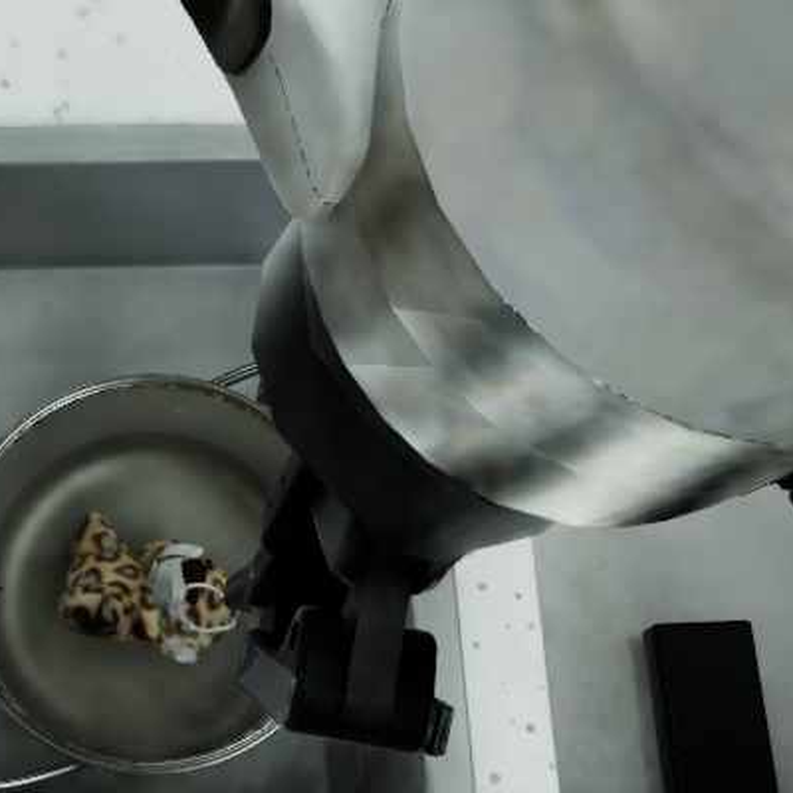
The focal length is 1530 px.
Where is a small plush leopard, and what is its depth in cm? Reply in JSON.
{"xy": [110, 593], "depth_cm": 50.6}
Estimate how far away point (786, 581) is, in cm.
108.6
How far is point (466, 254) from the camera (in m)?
0.171
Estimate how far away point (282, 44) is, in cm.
19.9
